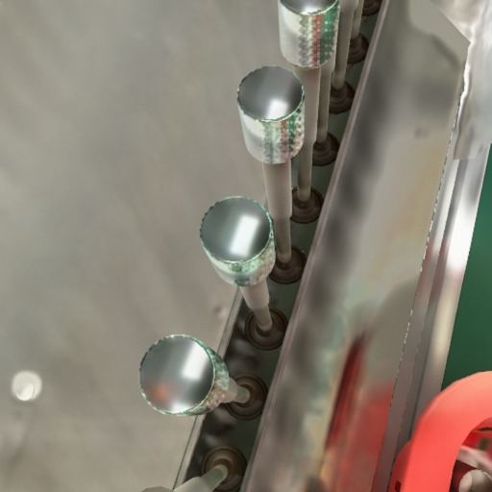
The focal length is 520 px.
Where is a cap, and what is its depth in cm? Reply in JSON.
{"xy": [267, 88], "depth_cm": 19.4}
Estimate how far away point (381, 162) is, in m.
0.410
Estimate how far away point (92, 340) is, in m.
0.384
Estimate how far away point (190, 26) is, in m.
0.463
